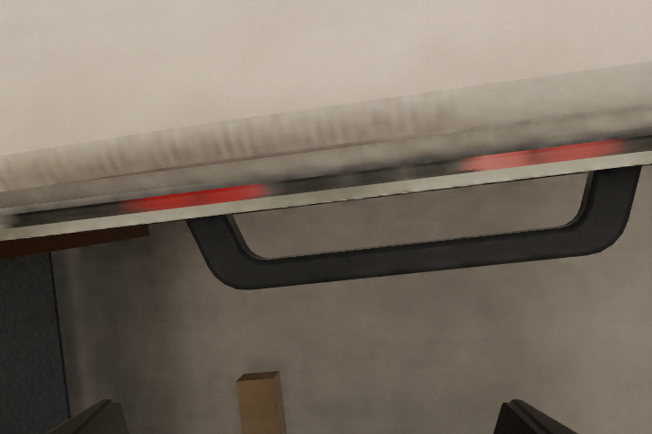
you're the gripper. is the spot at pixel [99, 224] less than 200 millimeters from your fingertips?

Yes

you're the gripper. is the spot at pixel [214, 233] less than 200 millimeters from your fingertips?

Yes

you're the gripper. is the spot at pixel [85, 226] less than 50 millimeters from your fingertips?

No

